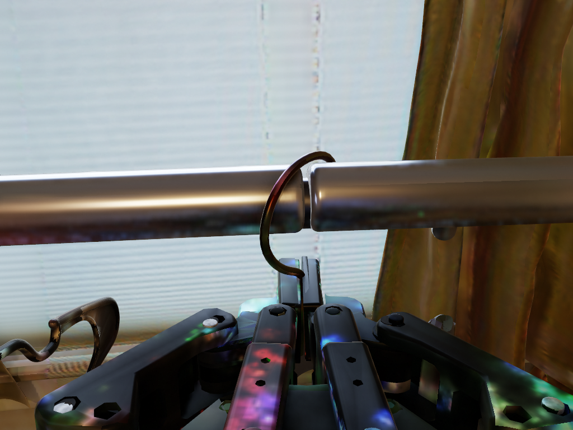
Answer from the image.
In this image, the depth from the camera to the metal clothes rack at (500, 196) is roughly 17.7 cm.
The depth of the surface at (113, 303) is 43.1 cm.
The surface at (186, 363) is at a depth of 16.5 cm.
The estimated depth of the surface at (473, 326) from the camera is 127.0 cm.
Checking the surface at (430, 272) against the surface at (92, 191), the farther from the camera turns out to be the surface at (430, 272).
